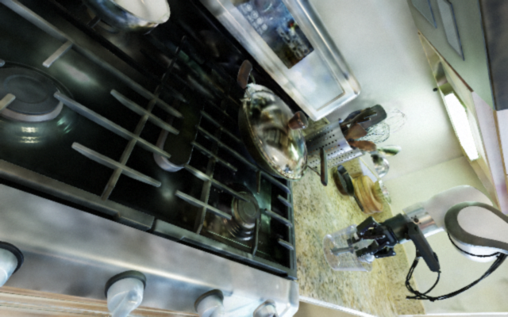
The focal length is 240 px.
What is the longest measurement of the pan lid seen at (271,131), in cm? 27.1cm
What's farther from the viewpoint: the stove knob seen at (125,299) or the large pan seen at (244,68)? the large pan
